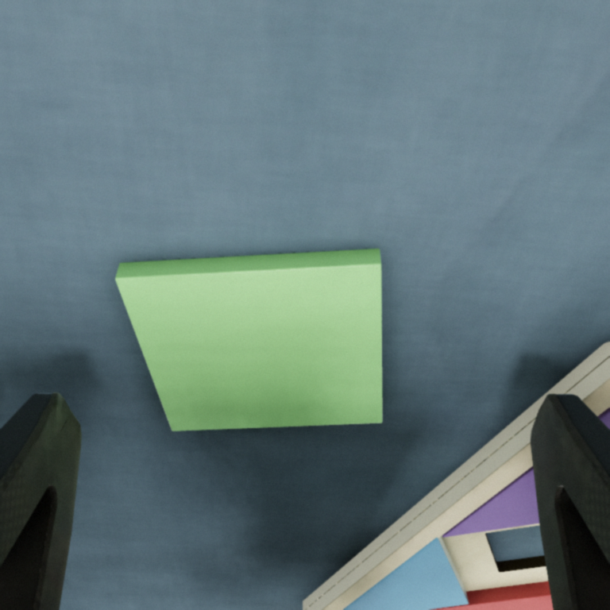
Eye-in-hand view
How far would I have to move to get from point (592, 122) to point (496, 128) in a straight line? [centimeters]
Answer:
1.3
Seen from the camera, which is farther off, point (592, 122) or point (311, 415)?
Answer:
point (311, 415)
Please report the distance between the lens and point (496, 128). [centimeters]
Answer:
9.8
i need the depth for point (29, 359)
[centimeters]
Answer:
13.4
